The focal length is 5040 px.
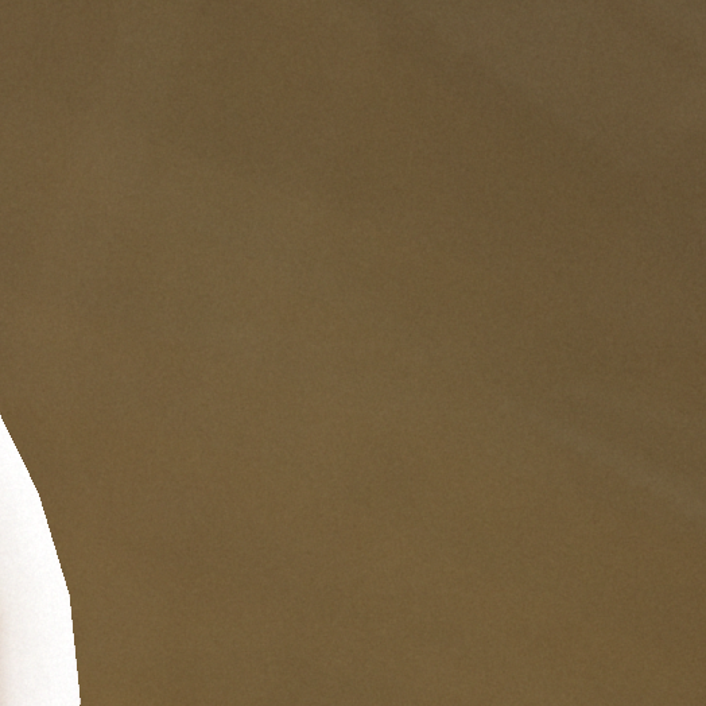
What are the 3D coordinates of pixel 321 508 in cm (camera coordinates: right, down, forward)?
(-0.3, 1.7, 54.0)

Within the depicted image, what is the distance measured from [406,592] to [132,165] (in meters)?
0.069

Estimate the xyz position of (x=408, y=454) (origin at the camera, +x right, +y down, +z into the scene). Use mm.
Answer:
(6, 11, 539)

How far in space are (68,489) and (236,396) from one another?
2.0 centimetres

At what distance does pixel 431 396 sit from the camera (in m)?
0.535

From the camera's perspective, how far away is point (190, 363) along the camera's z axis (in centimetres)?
52.3

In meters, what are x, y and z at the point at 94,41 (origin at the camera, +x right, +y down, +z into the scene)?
(-0.025, -0.031, 0.497)

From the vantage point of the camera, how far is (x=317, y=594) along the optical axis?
54.6 cm

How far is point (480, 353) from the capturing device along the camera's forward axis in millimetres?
534

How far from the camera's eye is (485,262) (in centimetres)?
52.7

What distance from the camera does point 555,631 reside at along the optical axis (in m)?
0.560

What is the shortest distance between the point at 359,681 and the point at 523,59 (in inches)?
3.14

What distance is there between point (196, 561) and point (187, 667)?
14 millimetres

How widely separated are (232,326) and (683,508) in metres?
0.063

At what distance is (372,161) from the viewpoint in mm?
515

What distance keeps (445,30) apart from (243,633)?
7.6cm

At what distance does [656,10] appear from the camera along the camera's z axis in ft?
1.691

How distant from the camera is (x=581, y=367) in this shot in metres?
0.539
